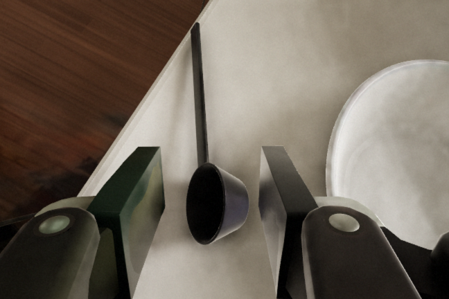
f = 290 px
distance from fingertips to the black measuring scoop seen at <211, 214>? Give it in m. Number only.
0.055
Left/right offset of the point at <198, 202> with respect to the end effector? Give it in m. Number only. Count right as positive.
-0.008
How far forward must the end effector still travel before its fingertips come level with the point at <404, 90>? Give it in m. Number only.
0.072
left/right + up/down from the gripper's centerline to the point at <404, 90>
Give it in m. Number only. Positive means right and down.
(+0.101, -0.016)
How far is the point at <198, 202> in front of your fingers, counting only the gripper's forward direction? Give it in m. Number only.
0.042
Would the jaws have to travel up or down in the wrist-cam image to be aimed directly at the point at <198, 202>?
down
